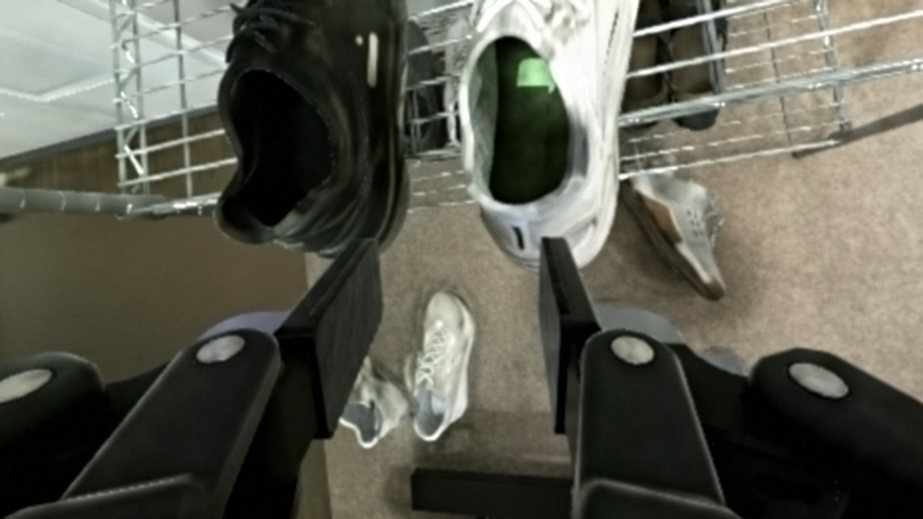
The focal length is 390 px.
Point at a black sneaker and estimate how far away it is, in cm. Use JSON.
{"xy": [309, 160], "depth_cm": 31.2}
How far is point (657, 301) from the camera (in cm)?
82.1
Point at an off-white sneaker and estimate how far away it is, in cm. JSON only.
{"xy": [452, 392], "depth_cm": 81.4}
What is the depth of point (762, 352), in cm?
77.2
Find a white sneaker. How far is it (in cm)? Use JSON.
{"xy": [583, 12], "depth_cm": 21.7}
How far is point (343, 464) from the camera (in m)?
0.968
